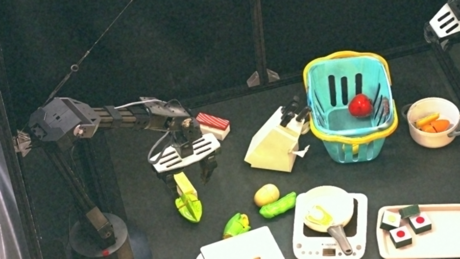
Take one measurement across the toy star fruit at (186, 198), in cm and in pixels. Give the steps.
Physical size: about 4.5 cm
Edges: (175, 203), (193, 195)
Size in the image = sqrt((193 - 175)^2 + (203 - 195)^2) = 20 px
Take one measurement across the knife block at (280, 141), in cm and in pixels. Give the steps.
Physical size: about 10.2 cm
Edges: (256, 133), (298, 147)
Size in the image = sqrt((298 - 256)^2 + (147 - 133)^2) = 44 px
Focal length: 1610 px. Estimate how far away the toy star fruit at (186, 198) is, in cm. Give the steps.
Distance from the camera = focal length * physical size / size in the image = 1610 * 4.5 / 20 = 362.2 cm
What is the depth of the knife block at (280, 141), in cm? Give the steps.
Distance from the camera = focal length * physical size / size in the image = 1610 * 10.2 / 44 = 373.2 cm
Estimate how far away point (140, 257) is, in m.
3.401
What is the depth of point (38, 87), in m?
3.632
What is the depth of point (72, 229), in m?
3.374
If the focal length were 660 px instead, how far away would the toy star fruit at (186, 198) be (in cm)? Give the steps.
Distance from the camera = focal length * physical size / size in the image = 660 * 4.5 / 20 = 148.5 cm
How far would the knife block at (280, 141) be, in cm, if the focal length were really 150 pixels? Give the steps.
Distance from the camera = focal length * physical size / size in the image = 150 * 10.2 / 44 = 34.8 cm
